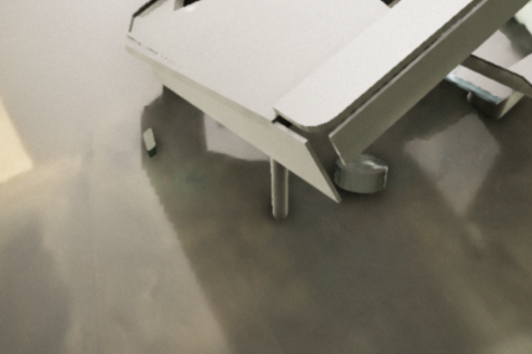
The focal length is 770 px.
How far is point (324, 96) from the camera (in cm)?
36.0
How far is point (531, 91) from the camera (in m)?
0.446
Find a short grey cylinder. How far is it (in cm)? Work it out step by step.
Position in the image: (360, 173)
Edges: (335, 171), (386, 175)
Span in the image = √((386 − 335)² + (175 − 171)²) = 51 px
Real span ≈ 3.4 cm
Depth = focal length × real span ÷ span in the image = 770 × 3.4 ÷ 51 = 51.3 cm
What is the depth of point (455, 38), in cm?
37.3
